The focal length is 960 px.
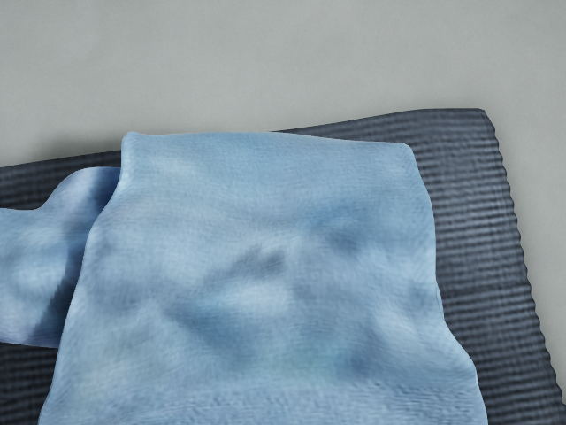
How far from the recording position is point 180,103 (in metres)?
0.345

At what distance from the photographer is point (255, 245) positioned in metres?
0.261

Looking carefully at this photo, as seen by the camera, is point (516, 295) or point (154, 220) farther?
point (516, 295)

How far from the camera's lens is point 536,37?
0.356m

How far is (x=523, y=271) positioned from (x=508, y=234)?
0.53 inches

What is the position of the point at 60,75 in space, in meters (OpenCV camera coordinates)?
(-0.080, -0.049, 0.347)

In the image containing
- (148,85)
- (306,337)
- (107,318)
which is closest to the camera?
(107,318)

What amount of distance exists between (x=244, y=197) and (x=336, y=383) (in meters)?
0.060

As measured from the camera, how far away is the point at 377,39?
354 millimetres

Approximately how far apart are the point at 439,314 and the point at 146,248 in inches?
3.24

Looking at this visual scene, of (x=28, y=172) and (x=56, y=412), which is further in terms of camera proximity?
(x=28, y=172)

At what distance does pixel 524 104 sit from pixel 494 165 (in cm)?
2.9

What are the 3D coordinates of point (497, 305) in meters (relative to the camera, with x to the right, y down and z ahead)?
(0.072, 0.031, 0.323)

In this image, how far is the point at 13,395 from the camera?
1.024 feet

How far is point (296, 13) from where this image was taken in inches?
14.02

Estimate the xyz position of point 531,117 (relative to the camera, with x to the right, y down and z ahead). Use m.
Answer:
(0.090, -0.034, 0.347)

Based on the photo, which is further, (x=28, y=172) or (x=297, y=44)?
(x=297, y=44)

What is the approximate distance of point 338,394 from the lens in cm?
27.9

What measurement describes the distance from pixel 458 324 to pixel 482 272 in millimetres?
20

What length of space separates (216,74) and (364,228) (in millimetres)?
110

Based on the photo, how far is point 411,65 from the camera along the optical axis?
1.153 feet

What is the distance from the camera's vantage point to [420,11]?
0.357 metres

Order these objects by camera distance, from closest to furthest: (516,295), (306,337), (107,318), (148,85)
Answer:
(107,318) → (306,337) → (516,295) → (148,85)
